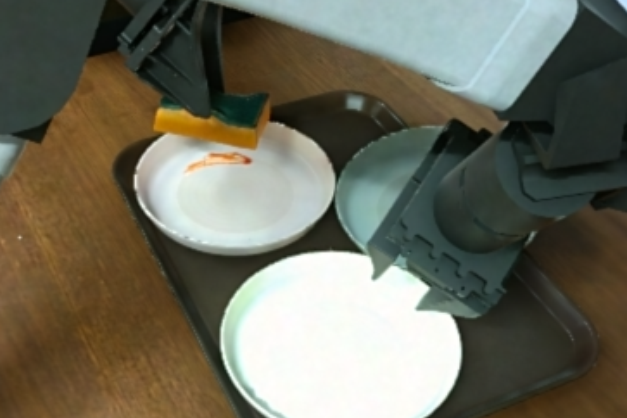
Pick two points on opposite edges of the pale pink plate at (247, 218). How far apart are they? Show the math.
Real size ≈ 18.3 cm
Opposite edges: (140, 202), (335, 178)
Size in pixels = √((335 - 140)² + (202 - 178)²) = 196 px
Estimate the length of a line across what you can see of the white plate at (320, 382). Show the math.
Real size ≈ 18.6 cm
Opposite edges: (221, 347), (460, 347)
Size in pixels = 460 - 221 = 239 px
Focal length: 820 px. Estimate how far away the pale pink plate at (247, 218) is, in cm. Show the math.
Depth = focal length × real size / size in pixels = 820 × 18.3 / 196 = 76.6 cm
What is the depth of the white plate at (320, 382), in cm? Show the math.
Depth = focal length × real size / size in pixels = 820 × 18.6 / 239 = 63.8 cm
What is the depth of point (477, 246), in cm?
49.1
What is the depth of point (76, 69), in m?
0.29
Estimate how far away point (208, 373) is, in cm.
63.9
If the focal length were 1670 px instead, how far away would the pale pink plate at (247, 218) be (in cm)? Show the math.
Depth = focal length × real size / size in pixels = 1670 × 18.3 / 196 = 155.9 cm
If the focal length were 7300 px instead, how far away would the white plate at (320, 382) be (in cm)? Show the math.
Depth = focal length × real size / size in pixels = 7300 × 18.6 / 239 = 568.1 cm
